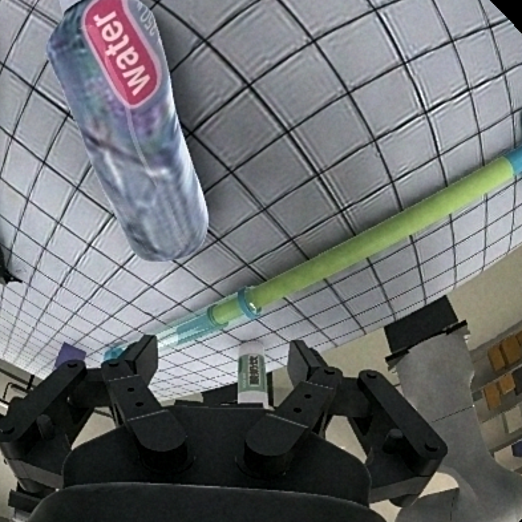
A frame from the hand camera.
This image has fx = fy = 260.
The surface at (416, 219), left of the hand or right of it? Right, that's it.
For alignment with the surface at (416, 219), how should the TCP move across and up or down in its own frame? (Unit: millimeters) Go 150 mm right and 86 mm up.
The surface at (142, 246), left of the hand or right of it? Left, that's it.
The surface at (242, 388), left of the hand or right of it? Right, that's it.
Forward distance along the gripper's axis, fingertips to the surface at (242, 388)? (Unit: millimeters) That'd be 133 mm.
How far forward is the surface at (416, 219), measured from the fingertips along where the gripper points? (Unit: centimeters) About 2.7 cm.
